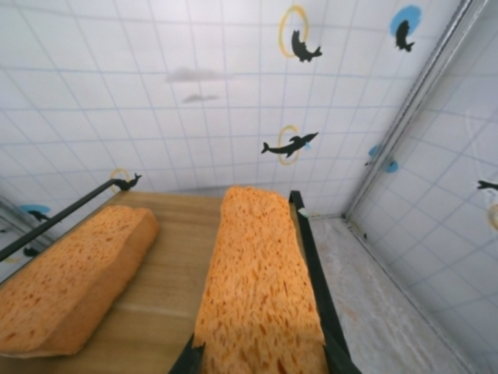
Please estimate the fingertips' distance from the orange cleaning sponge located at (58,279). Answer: 15.0 cm in a straight line.
